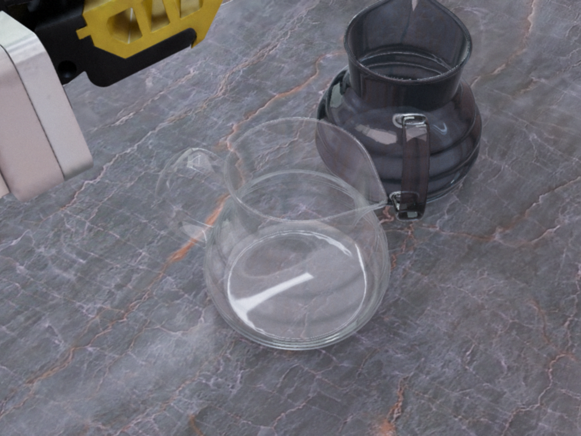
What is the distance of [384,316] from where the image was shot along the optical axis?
578 mm

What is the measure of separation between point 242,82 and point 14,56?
1.493 ft

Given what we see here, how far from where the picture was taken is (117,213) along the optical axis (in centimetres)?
63.0

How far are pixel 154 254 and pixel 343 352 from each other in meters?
0.131

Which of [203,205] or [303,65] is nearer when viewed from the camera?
[203,205]

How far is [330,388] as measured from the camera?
21.52 inches

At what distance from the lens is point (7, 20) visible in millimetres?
280

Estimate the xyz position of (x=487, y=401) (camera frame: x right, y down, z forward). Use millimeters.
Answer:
(105, 98, 541)

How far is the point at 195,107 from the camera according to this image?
69.4cm

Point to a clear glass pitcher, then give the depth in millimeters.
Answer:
(286, 254), 522 millimeters

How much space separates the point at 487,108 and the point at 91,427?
342mm

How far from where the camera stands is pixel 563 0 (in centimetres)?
77.5

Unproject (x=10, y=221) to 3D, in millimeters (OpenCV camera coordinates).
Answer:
(-172, 2, 625)

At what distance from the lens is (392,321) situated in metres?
0.576

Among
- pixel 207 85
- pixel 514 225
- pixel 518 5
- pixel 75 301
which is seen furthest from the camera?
pixel 518 5

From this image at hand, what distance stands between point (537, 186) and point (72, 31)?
1.301 feet

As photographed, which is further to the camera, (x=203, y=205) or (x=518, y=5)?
(x=518, y=5)

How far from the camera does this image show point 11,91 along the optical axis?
262 millimetres
